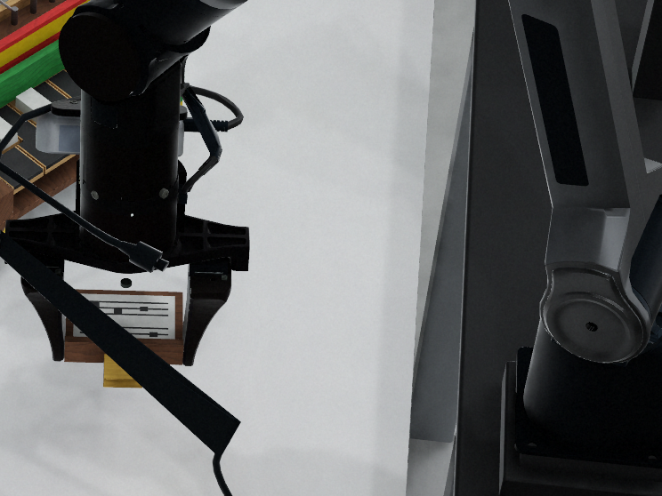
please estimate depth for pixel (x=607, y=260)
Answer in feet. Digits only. 5.4
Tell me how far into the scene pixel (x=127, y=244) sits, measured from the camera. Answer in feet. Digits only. 5.5
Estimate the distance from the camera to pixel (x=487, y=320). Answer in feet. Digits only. 6.2
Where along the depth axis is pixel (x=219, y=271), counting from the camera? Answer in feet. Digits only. 5.9
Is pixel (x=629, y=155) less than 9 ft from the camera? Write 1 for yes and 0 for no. 1
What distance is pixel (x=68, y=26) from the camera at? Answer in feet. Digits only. 5.5
